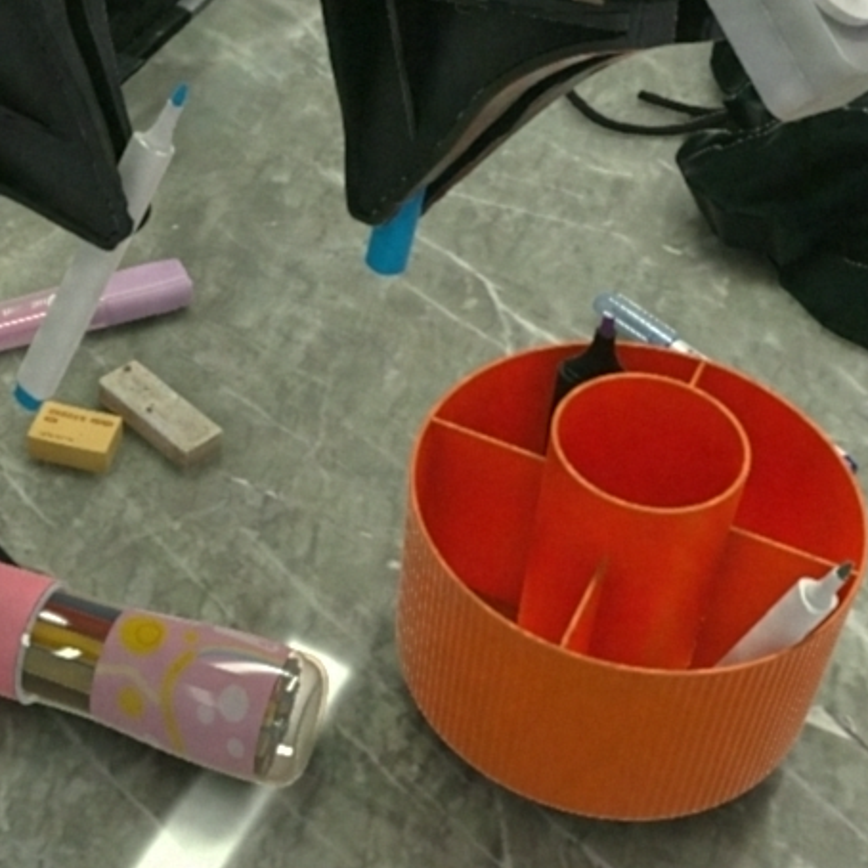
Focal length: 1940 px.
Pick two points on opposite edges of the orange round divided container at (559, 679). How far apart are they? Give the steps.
Actual span: about 16.7 cm
Edges: (525, 795), (699, 357)
Span in pixels = sqrt((699 - 525)^2 + (795 - 357)^2) = 471 px
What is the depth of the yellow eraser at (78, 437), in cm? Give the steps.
Actual span: about 3.5 cm
Edges: (30, 427), (118, 446)
Span in pixels = sqrt((118 - 30)^2 + (446 - 427)^2) = 90 px
Distance = focal length * actual span / span in pixels = 1940 * 3.5 / 90 = 75.4 cm
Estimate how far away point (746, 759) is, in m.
0.620
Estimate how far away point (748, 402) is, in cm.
67.9
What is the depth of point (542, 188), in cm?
91.2
